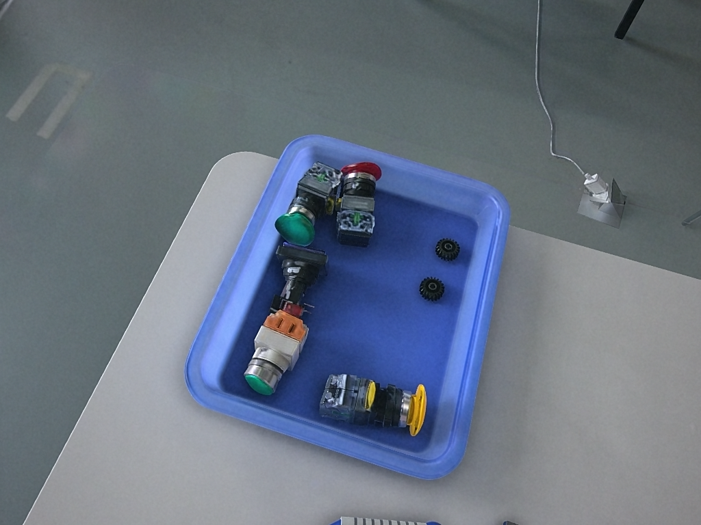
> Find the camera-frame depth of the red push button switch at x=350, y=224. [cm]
53.5
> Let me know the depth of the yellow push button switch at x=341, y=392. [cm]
44.7
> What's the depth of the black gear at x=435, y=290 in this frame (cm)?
53.0
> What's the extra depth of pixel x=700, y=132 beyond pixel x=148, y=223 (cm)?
30.4
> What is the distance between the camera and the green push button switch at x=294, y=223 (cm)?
52.0
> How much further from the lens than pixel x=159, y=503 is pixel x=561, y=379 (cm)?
7.4
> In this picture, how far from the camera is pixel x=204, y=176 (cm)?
149.4
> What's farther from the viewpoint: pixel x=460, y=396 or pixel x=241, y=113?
pixel x=241, y=113
